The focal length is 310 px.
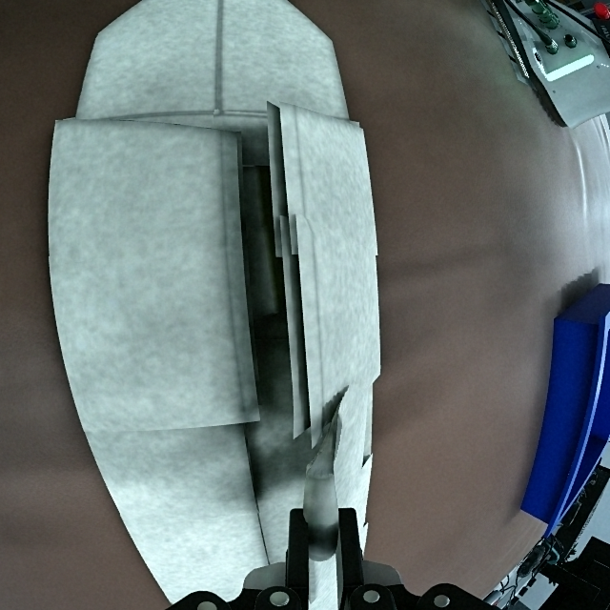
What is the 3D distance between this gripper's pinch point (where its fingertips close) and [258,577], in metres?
0.039

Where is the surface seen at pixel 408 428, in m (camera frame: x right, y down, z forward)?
(0.072, 0.086, 0.197)

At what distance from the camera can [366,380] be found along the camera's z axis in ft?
0.471

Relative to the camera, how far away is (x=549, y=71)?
0.732 feet

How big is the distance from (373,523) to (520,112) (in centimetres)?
42.9

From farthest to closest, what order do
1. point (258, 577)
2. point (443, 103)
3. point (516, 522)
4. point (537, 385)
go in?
point (516, 522)
point (537, 385)
point (443, 103)
point (258, 577)

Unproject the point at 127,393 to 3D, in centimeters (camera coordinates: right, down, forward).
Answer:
(-7.2, 3.6, 10.9)

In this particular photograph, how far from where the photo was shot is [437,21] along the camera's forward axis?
0.184 metres

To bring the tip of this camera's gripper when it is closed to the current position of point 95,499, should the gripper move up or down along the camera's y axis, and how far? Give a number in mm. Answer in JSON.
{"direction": "down", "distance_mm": 22}

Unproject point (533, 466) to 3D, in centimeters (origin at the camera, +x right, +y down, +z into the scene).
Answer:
(32.9, 23.3, 32.1)

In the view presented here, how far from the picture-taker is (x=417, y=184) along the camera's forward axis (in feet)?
0.599

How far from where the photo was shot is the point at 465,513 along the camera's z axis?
0.837ft

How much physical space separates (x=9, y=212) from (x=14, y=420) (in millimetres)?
102

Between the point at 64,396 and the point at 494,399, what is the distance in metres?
0.320

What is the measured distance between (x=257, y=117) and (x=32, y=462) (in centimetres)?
21.4

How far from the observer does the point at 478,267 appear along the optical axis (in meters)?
0.213

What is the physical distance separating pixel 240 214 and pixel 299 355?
6.0 cm

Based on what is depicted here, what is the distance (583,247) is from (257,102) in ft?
1.597

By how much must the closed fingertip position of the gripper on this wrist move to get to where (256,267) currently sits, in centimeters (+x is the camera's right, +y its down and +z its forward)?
(-2.5, -9.9, 2.4)

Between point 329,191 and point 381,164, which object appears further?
point 381,164

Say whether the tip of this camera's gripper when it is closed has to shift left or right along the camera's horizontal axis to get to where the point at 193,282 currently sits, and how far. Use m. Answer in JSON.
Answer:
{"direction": "left", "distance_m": 0.047}

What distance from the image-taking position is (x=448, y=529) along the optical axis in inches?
9.71

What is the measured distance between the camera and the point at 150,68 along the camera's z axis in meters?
0.108

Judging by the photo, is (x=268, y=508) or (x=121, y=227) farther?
(x=268, y=508)

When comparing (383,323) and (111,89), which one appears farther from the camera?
(383,323)

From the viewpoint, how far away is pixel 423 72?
7.12 inches

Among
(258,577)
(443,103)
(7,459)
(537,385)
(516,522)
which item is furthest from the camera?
(516,522)
